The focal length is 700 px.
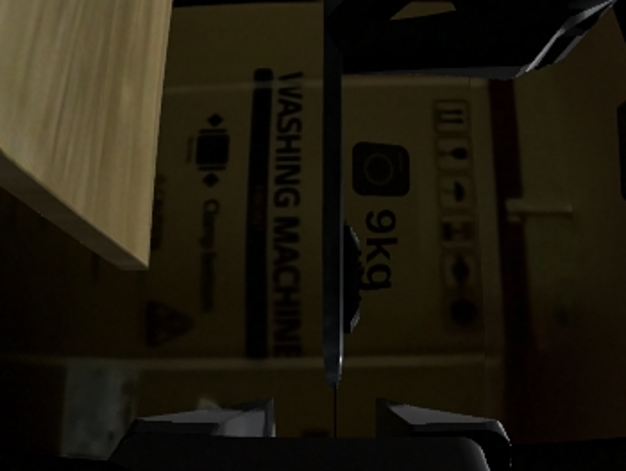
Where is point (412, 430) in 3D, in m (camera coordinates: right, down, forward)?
(0.019, 0.037, 0.130)

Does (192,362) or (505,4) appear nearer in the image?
(505,4)

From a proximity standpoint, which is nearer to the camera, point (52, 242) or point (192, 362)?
point (192, 362)

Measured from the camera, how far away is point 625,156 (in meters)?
0.260

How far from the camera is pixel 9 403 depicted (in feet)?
3.559

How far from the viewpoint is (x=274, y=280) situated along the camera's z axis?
111.2 cm

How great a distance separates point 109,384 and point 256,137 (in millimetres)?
477

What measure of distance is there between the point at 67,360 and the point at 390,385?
0.525m

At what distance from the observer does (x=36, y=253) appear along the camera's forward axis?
115.1cm

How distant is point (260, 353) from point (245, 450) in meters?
0.964

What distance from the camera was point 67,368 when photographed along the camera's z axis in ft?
3.568

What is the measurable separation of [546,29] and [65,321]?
3.396 ft

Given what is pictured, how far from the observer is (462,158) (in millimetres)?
1150

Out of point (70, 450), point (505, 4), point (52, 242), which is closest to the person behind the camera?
point (505, 4)

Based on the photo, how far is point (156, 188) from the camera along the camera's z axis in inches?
45.98

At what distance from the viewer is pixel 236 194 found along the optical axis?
115.8 centimetres

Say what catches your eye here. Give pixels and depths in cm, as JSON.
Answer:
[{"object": "silver utility knife", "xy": [337, 292], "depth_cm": 23.7}]

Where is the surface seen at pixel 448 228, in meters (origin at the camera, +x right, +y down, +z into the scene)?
(0.219, -0.012, 1.121)
